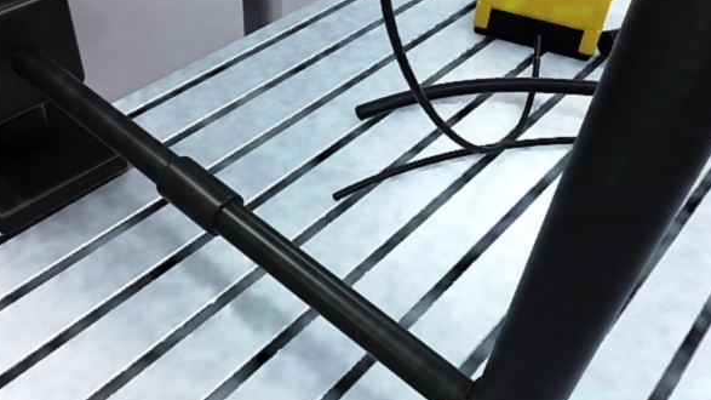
point <533, 367> or point <262, 136> nearer camera = point <533, 367>
camera proximity point <406, 285> vs point <522, 302> = point <522, 302>
point <588, 97> depth (from camera) (mm) = 414
point <503, 173> range from camera (mm) = 361
distance between point <262, 136> and point <503, 173> (mm) = 125
measured depth of point <221, 306> (mm) = 293
